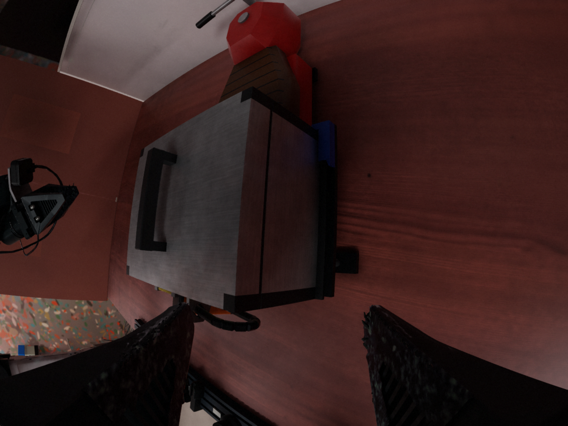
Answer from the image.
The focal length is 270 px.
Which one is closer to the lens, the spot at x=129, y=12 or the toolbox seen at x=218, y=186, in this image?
The toolbox seen at x=218, y=186.
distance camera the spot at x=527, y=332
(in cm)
17.0 centimeters.
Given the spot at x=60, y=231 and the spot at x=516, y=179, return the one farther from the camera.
The spot at x=60, y=231.
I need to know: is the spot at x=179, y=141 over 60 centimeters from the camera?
No.
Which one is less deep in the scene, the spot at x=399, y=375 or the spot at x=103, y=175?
The spot at x=399, y=375.
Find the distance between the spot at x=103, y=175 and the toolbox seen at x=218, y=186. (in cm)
90.3 centimeters.
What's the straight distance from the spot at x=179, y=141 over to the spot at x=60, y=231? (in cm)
84.0 centimeters.
